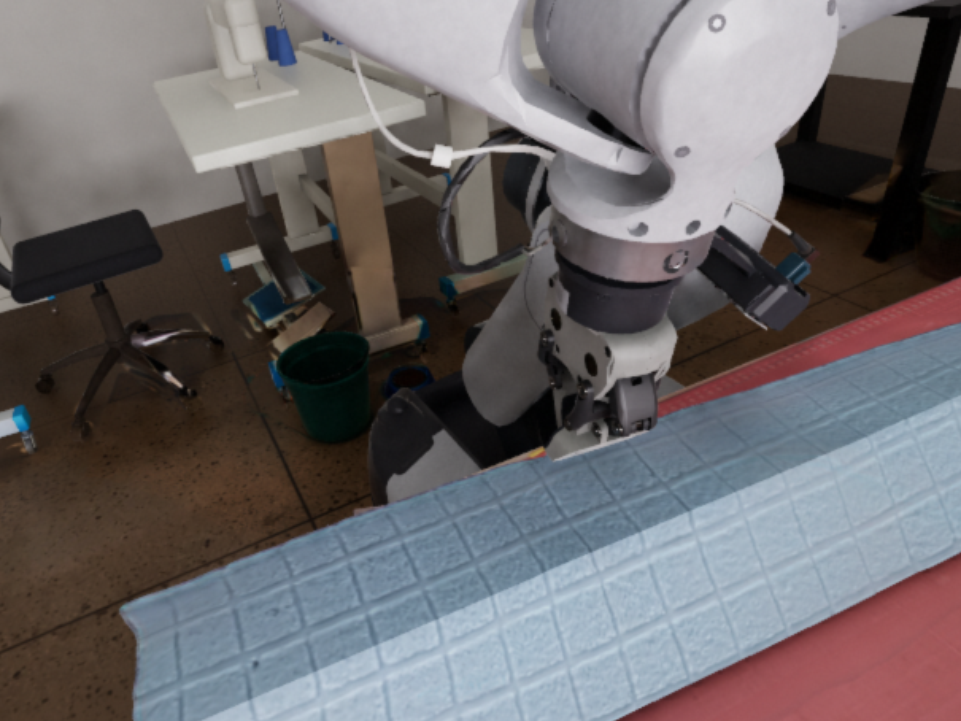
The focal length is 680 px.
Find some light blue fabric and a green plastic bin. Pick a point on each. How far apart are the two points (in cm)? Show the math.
Light blue fabric: pixel (517, 634), depth ≈ 35.9 cm
Green plastic bin: pixel (305, 372), depth ≈ 188.9 cm
Difference across the image ≈ 32.9 cm
Depth difference = 188.9 - 35.9 = 153.0 cm
Total distance = sqrt(difference across the image^2 + depth difference^2) = sqrt(32.9^2 + 153.0^2) = 156.5 cm
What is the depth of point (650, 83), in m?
0.231
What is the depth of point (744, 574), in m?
0.392
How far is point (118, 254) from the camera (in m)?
1.862
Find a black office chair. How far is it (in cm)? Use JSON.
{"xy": [84, 266], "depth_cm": 183.2}
